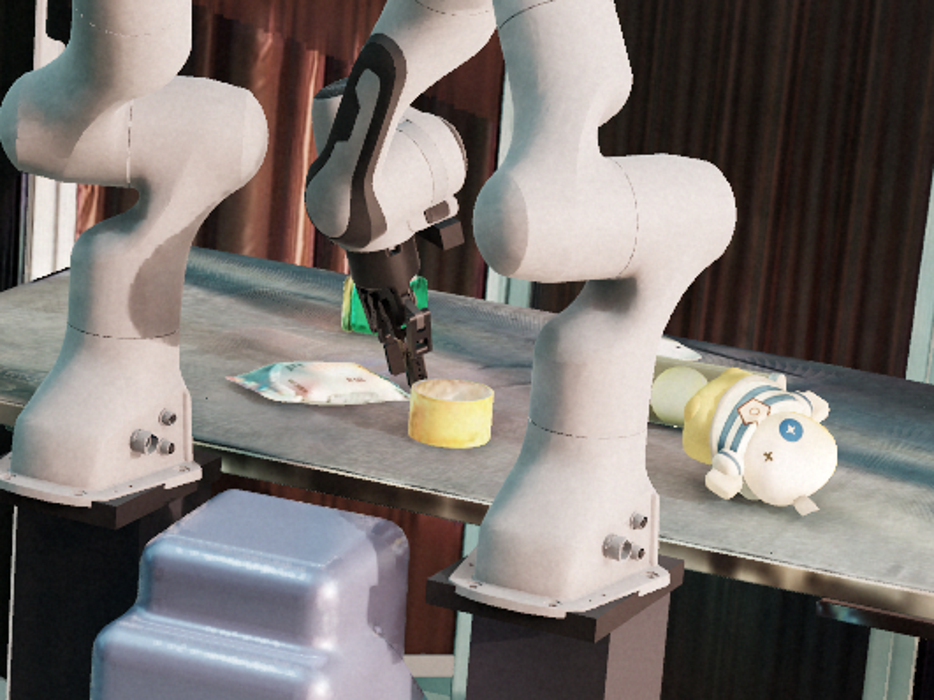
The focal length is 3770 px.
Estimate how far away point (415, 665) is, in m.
5.021
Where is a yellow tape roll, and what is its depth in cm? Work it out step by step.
Pixel: (435, 417)
Endpoints: (409, 409), (492, 416)
Apparent size = sqrt((492 - 409)^2 + (416 - 409)^2) = 83 px
True size ≈ 8.6 cm
Depth = focal length * true size / apparent size = 3770 * 8.6 / 83 = 390.6 cm
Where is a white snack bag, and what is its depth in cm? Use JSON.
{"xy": [301, 377], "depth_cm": 401.6}
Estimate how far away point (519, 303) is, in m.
4.865
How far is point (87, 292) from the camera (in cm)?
362.8
